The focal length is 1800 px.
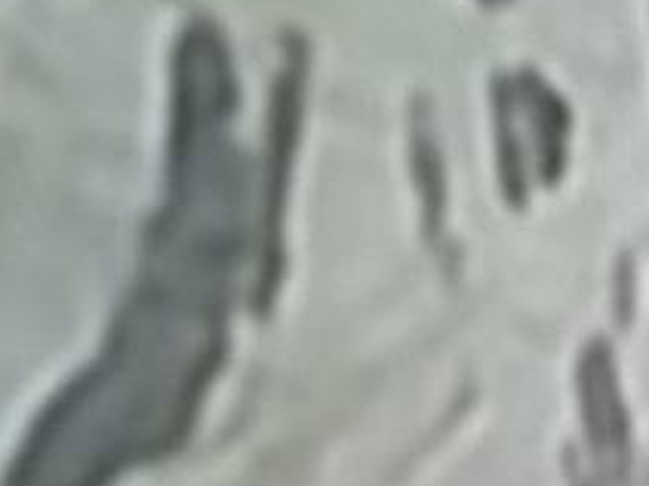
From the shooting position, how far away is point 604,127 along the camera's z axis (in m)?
0.240

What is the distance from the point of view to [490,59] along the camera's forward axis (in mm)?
228

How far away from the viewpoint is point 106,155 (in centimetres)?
20.0

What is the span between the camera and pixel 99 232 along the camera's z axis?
0.200 metres

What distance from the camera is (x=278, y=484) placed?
0.215 m

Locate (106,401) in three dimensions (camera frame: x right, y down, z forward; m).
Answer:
(-0.024, 0.017, 0.202)

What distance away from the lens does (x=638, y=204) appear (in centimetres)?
24.4

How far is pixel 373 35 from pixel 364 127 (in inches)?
0.44

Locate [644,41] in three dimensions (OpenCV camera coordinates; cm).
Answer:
(4.4, -2.8, 24.3)

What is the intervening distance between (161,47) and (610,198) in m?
0.071

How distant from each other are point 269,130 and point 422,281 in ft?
0.096

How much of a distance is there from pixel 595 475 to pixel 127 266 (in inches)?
3.02

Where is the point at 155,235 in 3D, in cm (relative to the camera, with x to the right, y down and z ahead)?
(-1.9, -0.1, 20.3)

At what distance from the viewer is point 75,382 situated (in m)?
0.199

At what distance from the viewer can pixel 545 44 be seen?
9.19 inches

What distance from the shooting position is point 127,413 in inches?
8.00
